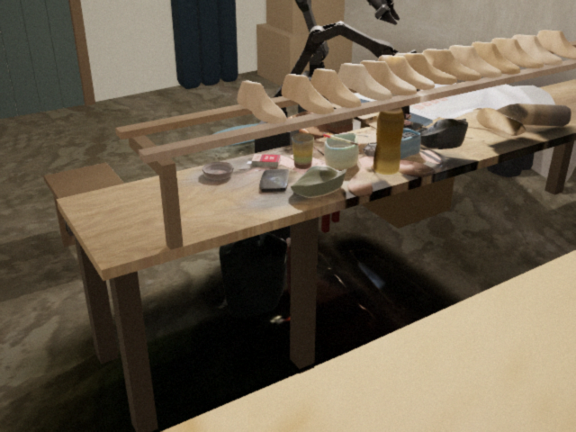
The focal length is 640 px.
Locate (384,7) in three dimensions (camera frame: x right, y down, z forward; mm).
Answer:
(408, -880, 2716)

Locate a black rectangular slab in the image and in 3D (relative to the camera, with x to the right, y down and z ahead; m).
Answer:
(269,182), at (-0.057, -0.104, 1.982)

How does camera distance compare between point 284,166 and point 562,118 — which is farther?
point 562,118

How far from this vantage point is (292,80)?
6.179ft

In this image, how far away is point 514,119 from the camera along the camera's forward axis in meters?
2.42

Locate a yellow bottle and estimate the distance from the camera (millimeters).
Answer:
[387,125], 1971 millimeters

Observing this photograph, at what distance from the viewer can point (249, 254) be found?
2.25 meters

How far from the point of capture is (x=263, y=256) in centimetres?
225.6

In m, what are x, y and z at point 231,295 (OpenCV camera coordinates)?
(-0.202, 0.286, 2.313)

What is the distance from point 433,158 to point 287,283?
746 millimetres

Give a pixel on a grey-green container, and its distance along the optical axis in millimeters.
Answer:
(322, 180), 1892 millimeters

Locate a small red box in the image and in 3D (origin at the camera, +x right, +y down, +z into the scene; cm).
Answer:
(256, 159), at (-10.5, -18.5, 211.7)

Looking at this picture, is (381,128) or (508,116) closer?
(381,128)

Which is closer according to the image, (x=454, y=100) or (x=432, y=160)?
(x=432, y=160)

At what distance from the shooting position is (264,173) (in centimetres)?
204.0

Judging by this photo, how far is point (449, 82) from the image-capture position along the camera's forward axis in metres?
2.04

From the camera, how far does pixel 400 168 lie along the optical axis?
209.5 cm

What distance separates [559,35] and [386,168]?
2.982 feet

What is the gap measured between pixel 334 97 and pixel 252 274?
0.73 meters

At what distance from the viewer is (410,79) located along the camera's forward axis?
201.6 centimetres

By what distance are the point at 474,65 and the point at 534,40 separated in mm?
321
